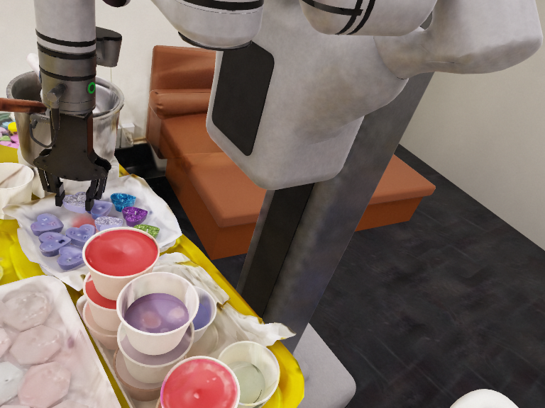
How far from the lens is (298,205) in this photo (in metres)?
0.770

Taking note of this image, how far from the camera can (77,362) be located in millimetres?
409

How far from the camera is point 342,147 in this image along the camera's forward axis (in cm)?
60.1

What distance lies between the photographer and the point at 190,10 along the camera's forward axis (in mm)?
257

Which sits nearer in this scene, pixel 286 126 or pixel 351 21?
pixel 351 21

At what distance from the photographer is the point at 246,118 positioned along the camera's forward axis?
0.550 meters

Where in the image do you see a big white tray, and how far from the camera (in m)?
[94, 389], 0.389 m

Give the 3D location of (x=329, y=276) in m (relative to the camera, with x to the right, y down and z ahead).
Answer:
(0.140, 0.178, 0.940)

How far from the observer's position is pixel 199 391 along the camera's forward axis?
341mm

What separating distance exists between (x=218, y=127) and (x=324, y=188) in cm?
22.5

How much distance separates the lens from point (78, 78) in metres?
0.424

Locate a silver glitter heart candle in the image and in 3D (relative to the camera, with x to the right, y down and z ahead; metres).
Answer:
(78,205), at (-0.275, 0.003, 0.545)

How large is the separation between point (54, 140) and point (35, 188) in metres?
0.199

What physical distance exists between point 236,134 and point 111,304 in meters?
0.301

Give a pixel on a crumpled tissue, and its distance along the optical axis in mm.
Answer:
[171, 257], 552 mm

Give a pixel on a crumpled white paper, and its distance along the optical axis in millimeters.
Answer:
(265,336), 479 millimeters

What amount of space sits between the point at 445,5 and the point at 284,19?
183 millimetres

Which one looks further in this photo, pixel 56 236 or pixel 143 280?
pixel 56 236

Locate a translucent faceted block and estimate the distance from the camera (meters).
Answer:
(21, 317), 0.427 meters

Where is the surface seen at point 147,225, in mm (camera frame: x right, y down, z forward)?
(-188, 33, 579)

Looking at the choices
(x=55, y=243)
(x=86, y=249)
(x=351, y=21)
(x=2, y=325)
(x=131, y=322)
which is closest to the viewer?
(x=351, y=21)

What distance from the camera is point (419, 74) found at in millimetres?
638
